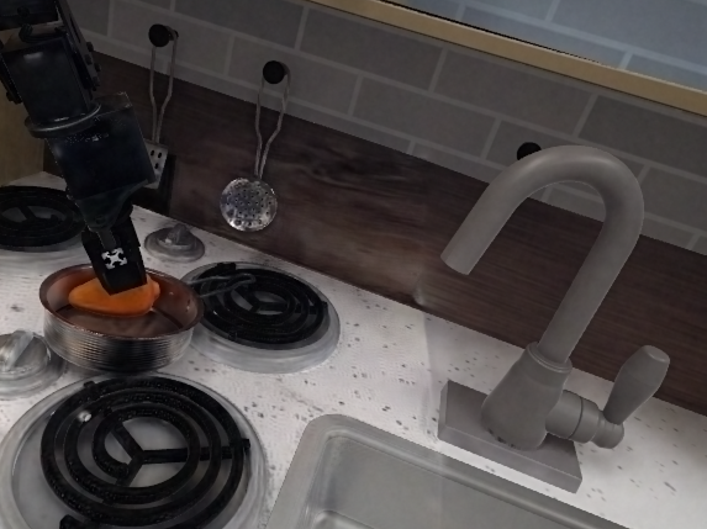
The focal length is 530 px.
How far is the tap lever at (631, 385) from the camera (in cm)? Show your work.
Actual size ~ 5.5 cm
Edge pixels: (603, 414), (664, 352)
Apparent size = sqrt((664 - 603)**2 + (414 - 352)**2) = 87 px
Distance from the camera = focal length * actual size / apparent size = 530 * 5.5 / 87 = 33.5 cm
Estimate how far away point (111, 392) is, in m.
0.300
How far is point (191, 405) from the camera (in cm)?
29.8
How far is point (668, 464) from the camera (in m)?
0.392
